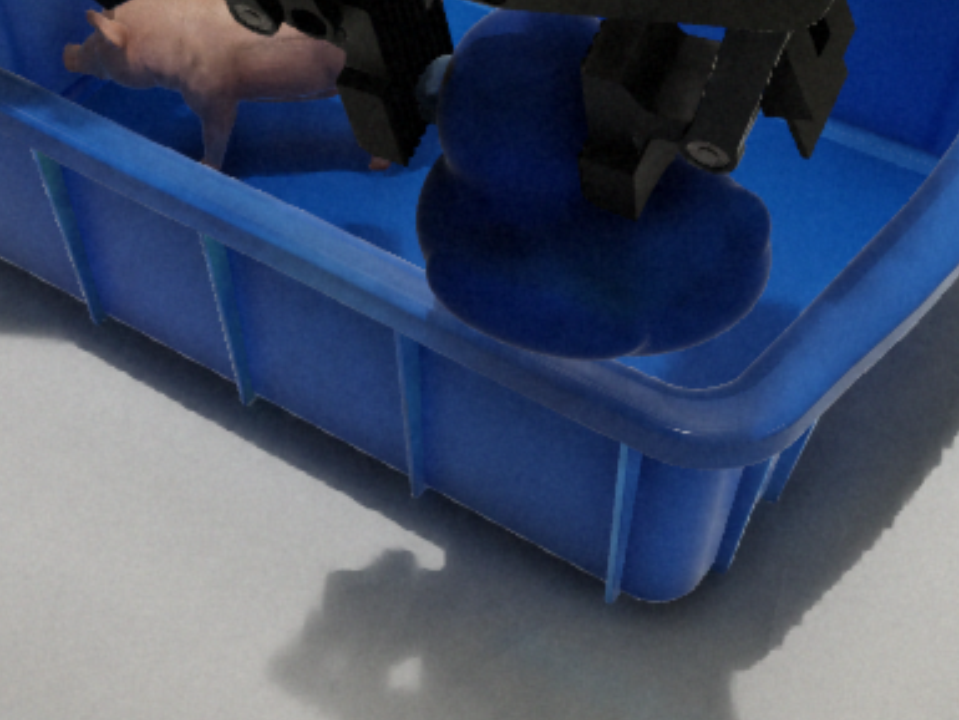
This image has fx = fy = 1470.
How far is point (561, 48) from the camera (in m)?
0.192
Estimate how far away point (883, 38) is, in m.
0.361
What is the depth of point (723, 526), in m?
0.296
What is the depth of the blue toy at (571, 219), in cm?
20.7
